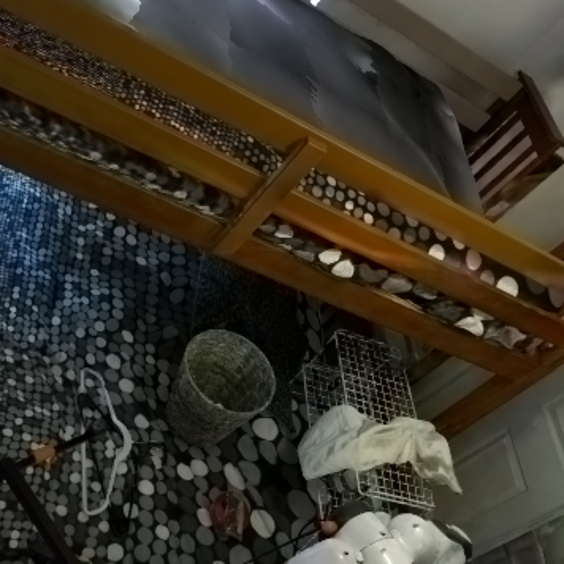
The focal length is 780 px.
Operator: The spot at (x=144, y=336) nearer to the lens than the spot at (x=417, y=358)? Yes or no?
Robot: yes
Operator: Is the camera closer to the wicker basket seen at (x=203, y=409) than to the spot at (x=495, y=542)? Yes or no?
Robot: yes
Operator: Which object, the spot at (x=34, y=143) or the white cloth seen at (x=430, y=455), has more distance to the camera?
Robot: Of the spot at (x=34, y=143) and the white cloth seen at (x=430, y=455), the more distant from the viewpoint is the white cloth seen at (x=430, y=455).
